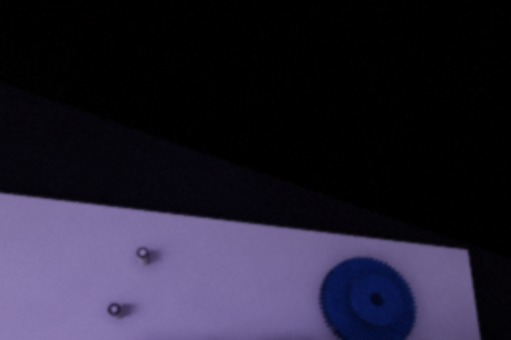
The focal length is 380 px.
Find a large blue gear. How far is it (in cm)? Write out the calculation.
Position in the image: (361, 320)
Endpoints: (322, 305), (413, 305)
Size in the image = 413 - 322 = 91 px
Physical size ~ 6.1 cm
Depth = focal length * physical size / size in the image = 380 * 6.1 / 91 = 25.5 cm
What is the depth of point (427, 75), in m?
0.584
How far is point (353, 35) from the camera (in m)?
0.564
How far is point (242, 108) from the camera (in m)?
0.792
